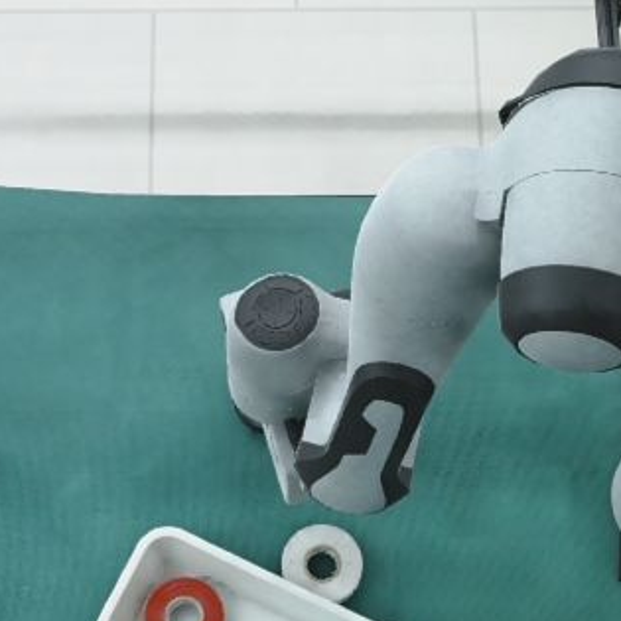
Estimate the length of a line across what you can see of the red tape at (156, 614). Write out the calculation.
Physical span: about 7.6 cm
Opposite edges: (143, 617), (224, 617)
Span in the image = 224 - 143 = 81 px
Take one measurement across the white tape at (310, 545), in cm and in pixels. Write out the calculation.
Physical span: about 7.6 cm
Opposite edges: (288, 542), (360, 578)
Span in the image = sqrt((360 - 288)^2 + (578 - 542)^2) = 80 px
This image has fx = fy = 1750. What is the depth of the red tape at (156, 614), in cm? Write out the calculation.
Distance = focal length * physical span / span in the image = 1750 * 7.6 / 81 = 164.2 cm
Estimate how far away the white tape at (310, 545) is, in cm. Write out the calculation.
Distance = focal length * physical span / span in the image = 1750 * 7.6 / 80 = 166.2 cm
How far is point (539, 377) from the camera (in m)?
1.753
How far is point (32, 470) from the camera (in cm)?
171.3
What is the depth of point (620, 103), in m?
1.120
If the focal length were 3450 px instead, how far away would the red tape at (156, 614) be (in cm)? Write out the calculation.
Distance = focal length * physical span / span in the image = 3450 * 7.6 / 81 = 323.7 cm
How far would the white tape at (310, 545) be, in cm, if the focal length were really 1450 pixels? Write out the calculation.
Distance = focal length * physical span / span in the image = 1450 * 7.6 / 80 = 137.8 cm
